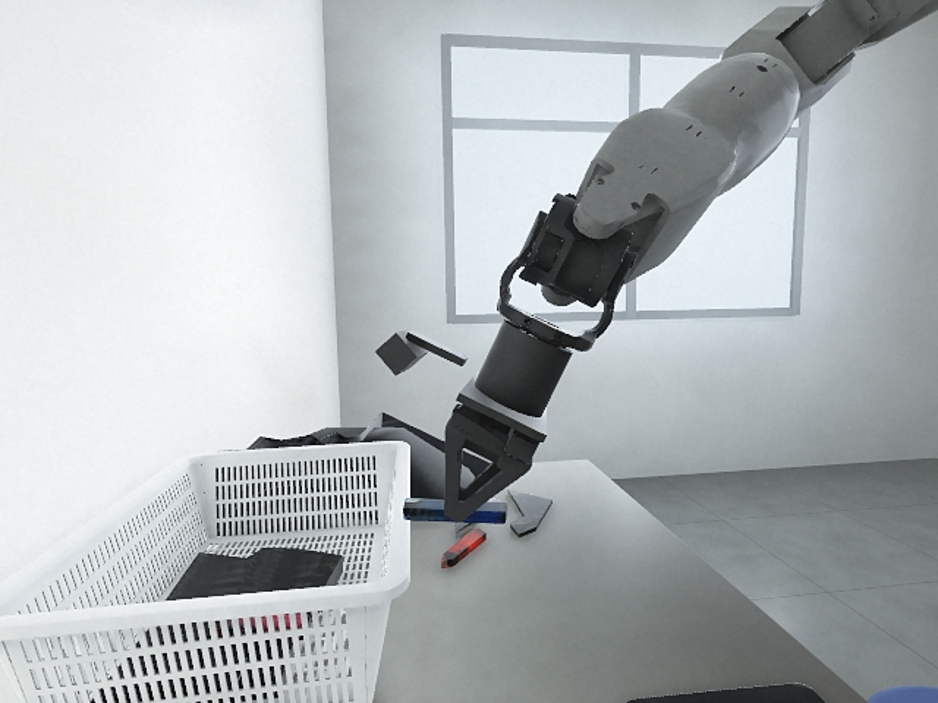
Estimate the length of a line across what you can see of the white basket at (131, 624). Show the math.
Physical size ≈ 31.1 cm
Edge pixels: (16, 571), (410, 571)
Size in pixels = 410 − 16 = 394 px
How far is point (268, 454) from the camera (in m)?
0.711
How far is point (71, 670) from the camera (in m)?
0.420
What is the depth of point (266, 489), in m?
0.717
